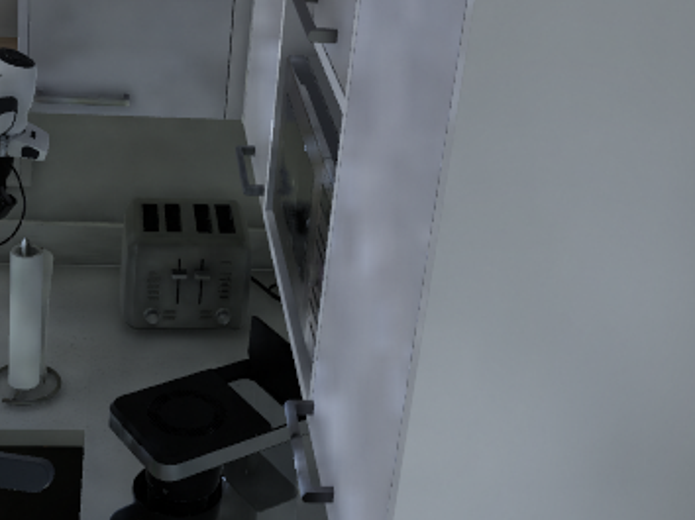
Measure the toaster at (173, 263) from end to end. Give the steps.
Actual size ~ 26.6 cm
Endpoints: (121, 262), (250, 265)
Size in the image = sqrt((250 - 121)**2 + (265 - 262)**2) = 129 px
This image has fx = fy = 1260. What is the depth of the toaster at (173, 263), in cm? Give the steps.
Depth = focal length * actual size / size in the image = 1260 * 26.6 / 129 = 259.8 cm
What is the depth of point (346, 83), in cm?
137.7
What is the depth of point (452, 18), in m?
0.95
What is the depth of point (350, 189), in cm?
132.7
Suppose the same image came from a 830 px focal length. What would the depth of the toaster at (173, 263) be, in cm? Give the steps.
Depth = focal length * actual size / size in the image = 830 * 26.6 / 129 = 171.1 cm
